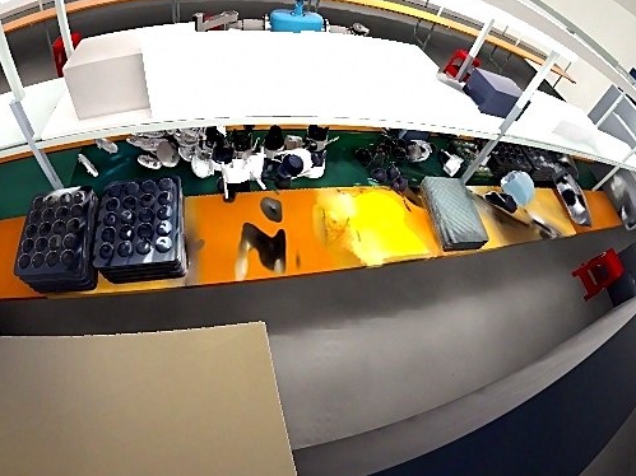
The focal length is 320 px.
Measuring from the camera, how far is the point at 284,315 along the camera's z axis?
185.0 centimetres

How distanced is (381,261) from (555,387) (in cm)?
95.8

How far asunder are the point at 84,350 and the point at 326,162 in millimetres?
1297

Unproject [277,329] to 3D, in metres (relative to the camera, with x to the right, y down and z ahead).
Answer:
(-0.240, 0.534, 1.795)

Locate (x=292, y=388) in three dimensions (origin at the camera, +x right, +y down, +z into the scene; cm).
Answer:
(-14.4, 84.3, 163.0)

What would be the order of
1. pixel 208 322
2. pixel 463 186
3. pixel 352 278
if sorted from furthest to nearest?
pixel 352 278 → pixel 208 322 → pixel 463 186

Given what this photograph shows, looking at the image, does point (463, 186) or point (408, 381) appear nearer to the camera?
point (463, 186)

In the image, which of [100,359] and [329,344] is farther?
[329,344]

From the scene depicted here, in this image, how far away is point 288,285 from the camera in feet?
6.407

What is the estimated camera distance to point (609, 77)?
552 mm

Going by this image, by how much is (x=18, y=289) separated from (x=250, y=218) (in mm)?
1060

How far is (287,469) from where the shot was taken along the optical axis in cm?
62.4

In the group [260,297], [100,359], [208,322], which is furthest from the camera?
[260,297]

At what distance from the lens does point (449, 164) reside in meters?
1.633

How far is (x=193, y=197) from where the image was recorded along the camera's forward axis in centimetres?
125.8

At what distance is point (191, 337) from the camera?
0.747 meters

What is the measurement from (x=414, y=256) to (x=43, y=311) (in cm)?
222.7

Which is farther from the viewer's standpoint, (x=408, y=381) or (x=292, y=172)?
(x=408, y=381)

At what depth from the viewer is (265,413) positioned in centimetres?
69.0

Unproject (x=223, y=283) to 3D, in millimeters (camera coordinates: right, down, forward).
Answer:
(-342, 164, 1108)

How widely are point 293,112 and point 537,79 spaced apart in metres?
1.041

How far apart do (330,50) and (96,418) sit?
1206 mm

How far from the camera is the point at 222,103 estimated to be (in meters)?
0.894
